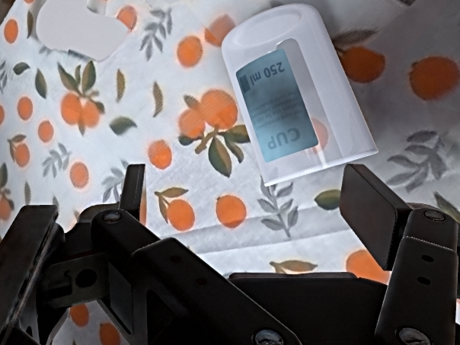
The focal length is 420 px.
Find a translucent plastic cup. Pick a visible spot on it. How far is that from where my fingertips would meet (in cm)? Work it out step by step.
Where the fingertips would meet: at (240, 175), depth ≈ 17.3 cm
Translucent plastic cup: at (289, 136), depth ≈ 19.0 cm
Ahead = object depth - fingertip depth = 19.0 - 17.3 = 1.7 cm
Right of the fingertips ≈ 2.5 cm
Down from the fingertips ≈ -1.5 cm
Total distance = √(ahead² + right² + down²) = √(1.7² + 2.5² + (-1.5)²) = 3.4 cm
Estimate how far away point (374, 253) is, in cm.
13.8
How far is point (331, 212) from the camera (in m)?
0.232
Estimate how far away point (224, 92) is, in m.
0.270
